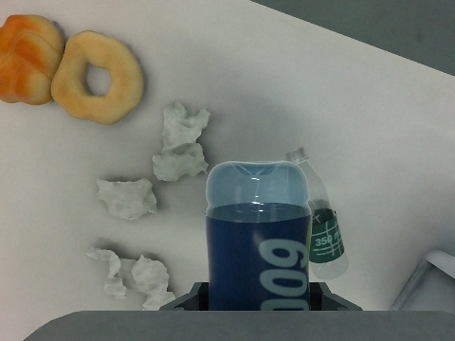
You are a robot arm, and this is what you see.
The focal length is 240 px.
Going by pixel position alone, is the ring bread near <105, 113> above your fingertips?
yes

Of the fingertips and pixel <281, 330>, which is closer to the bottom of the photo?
pixel <281, 330>

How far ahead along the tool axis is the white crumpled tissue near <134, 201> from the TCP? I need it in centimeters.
14.7

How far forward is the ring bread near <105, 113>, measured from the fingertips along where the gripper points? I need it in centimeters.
12.6

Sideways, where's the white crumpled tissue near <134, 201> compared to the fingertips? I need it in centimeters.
left 16.3

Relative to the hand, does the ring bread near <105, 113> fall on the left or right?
left

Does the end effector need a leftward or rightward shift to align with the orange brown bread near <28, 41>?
left

